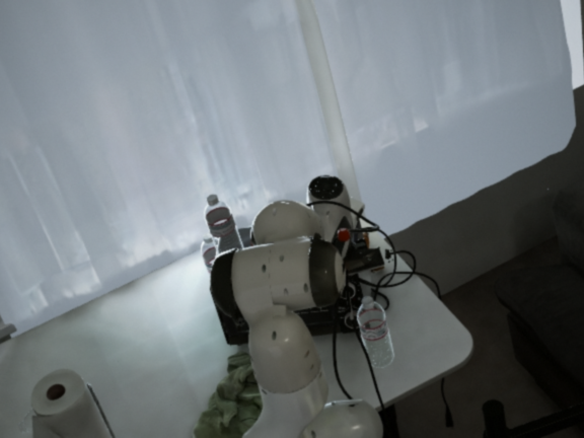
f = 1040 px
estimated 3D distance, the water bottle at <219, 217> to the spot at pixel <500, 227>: 4.8 feet
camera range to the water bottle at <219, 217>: 7.9 feet
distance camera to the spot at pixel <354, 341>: 8.2 feet
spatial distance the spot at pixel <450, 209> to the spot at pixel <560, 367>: 2.4 feet
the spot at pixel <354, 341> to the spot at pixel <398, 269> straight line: 0.9 feet
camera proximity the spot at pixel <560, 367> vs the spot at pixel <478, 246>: the spot at pixel <560, 367>
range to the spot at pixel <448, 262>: 11.6 feet
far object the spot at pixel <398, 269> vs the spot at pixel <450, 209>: the spot at pixel <450, 209>
